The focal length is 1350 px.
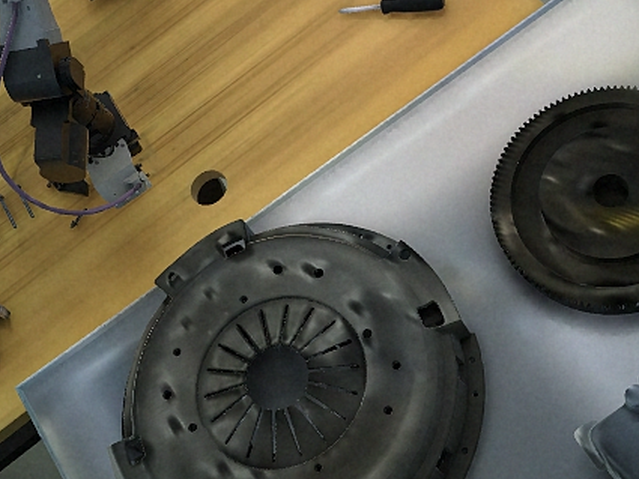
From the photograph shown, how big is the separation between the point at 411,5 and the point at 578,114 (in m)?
0.336

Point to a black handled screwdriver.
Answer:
[432, 0]

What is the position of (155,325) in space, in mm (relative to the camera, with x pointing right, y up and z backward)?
(-193, -101, -1606)

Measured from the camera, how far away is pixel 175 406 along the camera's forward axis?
1.551 metres

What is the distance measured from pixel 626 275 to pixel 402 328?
0.259 metres

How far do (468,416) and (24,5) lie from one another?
2.297 ft

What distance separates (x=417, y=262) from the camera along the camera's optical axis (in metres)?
1.548

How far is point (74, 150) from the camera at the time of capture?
1.643m

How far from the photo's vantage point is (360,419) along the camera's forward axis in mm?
1481

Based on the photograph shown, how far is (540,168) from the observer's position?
5.195 ft

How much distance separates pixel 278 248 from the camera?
1592mm

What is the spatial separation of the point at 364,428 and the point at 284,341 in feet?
0.451

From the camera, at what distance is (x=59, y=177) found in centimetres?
166.9

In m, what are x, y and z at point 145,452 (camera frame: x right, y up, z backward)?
(-0.196, -0.240, -1.541)

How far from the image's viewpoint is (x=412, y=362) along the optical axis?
1.489 m
